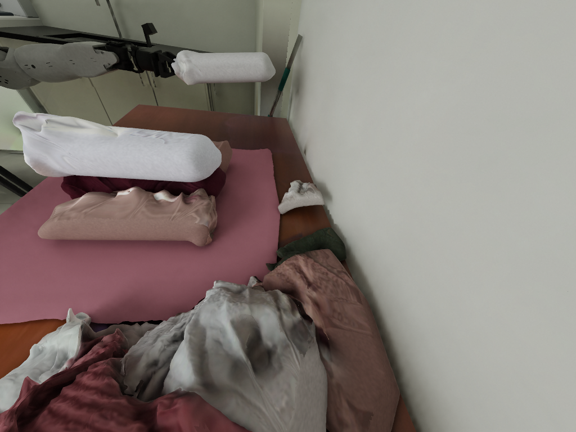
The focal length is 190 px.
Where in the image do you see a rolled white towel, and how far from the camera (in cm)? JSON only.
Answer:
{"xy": [196, 69], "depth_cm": 65.8}

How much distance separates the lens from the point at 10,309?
299 mm

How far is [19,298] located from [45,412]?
0.296m

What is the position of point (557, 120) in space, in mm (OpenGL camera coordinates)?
(223, 79, -155)

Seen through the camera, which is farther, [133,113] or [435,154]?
[133,113]

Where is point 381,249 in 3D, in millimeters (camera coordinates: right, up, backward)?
(182, -65, -363)

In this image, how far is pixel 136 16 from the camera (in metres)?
1.690

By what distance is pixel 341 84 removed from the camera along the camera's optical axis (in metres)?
0.510

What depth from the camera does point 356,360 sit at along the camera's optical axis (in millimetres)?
283

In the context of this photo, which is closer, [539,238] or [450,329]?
[539,238]

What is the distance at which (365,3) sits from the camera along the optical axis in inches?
15.85

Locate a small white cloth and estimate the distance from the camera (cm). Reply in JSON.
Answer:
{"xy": [306, 194], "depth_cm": 54.5}

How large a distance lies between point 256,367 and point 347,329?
6.59 inches

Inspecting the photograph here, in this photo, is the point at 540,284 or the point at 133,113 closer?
the point at 540,284

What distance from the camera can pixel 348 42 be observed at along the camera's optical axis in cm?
47.4

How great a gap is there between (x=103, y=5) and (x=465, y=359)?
3.031 m

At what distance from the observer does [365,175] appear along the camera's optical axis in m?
0.409

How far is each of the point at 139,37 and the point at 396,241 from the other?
9.139 feet

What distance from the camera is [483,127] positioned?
0.204 m

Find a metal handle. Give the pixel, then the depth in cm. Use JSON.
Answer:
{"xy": [284, 81], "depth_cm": 97.9}
